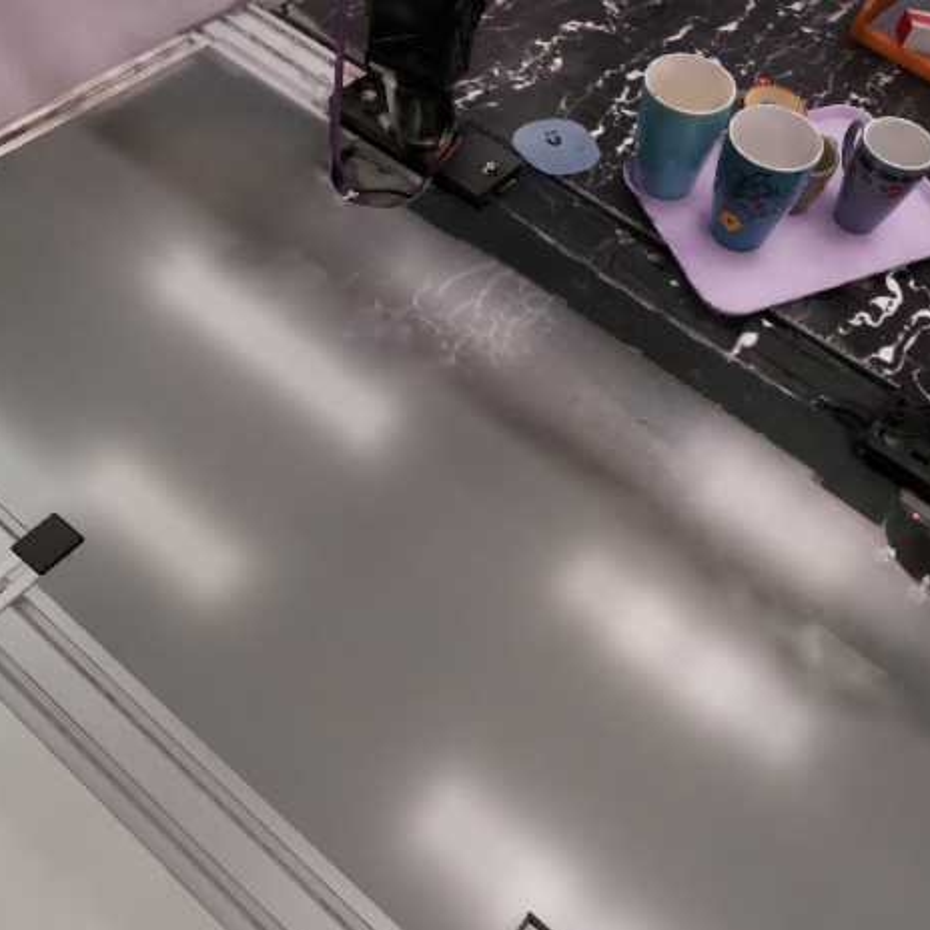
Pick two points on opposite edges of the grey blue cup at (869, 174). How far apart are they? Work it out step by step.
True span ≈ 6.9 cm
Edges: (842, 171), (919, 182)
Span in the image = √((919 - 842)² + (182 - 171)²) = 78 px
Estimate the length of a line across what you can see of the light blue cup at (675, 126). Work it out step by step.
True span ≈ 7.7 cm
Edges: (637, 120), (721, 135)
Span in the image = √((721 - 637)² + (135 - 120)²) = 85 px
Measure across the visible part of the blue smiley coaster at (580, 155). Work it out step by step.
True span ≈ 8.7 cm
Edges: (513, 147), (597, 147)
Span in the image = 597 - 513 = 84 px
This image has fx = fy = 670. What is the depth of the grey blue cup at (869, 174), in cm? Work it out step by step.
Depth = focal length × true span / span in the image = 670 × 6.9 / 78 = 59.3 cm
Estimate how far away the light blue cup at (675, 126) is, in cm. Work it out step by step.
Depth = focal length × true span / span in the image = 670 × 7.7 / 85 = 60.7 cm
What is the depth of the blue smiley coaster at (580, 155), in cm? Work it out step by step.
Depth = focal length × true span / span in the image = 670 × 8.7 / 84 = 69.4 cm
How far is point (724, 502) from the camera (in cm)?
53.7
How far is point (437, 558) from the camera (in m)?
0.49
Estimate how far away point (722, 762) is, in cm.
45.1
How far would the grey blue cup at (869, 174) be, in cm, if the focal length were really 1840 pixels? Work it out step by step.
Depth = focal length × true span / span in the image = 1840 × 6.9 / 78 = 162.8 cm
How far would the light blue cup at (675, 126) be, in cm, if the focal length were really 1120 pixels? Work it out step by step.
Depth = focal length × true span / span in the image = 1120 × 7.7 / 85 = 101.5 cm
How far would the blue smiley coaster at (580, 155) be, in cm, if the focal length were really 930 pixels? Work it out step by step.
Depth = focal length × true span / span in the image = 930 × 8.7 / 84 = 96.3 cm
